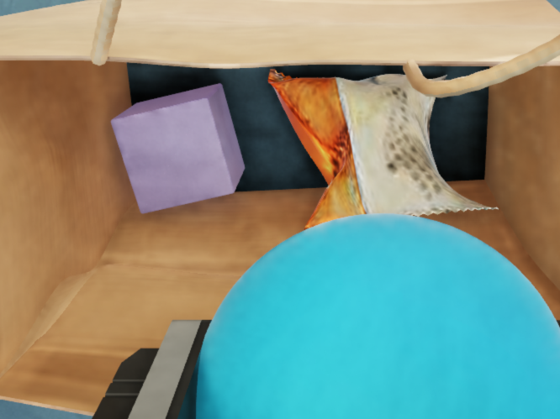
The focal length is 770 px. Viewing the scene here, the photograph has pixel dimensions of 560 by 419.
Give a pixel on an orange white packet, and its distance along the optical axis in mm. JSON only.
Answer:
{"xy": [347, 146], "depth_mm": 376}

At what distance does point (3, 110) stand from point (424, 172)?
198 millimetres

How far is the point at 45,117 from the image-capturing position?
299mm

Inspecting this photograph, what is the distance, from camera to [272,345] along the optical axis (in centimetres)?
10.5

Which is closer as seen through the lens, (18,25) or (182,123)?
(18,25)

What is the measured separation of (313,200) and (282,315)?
314 millimetres

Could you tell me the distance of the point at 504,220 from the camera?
0.376 metres

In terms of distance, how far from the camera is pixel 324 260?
0.362 ft

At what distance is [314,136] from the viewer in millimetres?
395

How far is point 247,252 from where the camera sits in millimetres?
373

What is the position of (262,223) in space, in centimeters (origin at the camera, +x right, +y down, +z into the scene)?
(-0.9, 0.7, 39.5)

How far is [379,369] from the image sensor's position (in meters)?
0.098

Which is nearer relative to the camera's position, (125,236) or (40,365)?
(40,365)

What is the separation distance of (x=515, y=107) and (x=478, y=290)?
280 millimetres

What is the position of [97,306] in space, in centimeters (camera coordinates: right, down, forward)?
(-6.1, 3.2, 26.0)

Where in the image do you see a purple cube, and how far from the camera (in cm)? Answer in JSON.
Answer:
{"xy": [186, 130], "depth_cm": 38.1}

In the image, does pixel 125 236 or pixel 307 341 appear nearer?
pixel 307 341

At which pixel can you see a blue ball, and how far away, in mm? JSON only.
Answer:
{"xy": [422, 336], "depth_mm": 99}

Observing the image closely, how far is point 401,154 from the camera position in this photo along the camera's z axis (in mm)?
377

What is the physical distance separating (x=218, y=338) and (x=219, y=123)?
0.929 feet
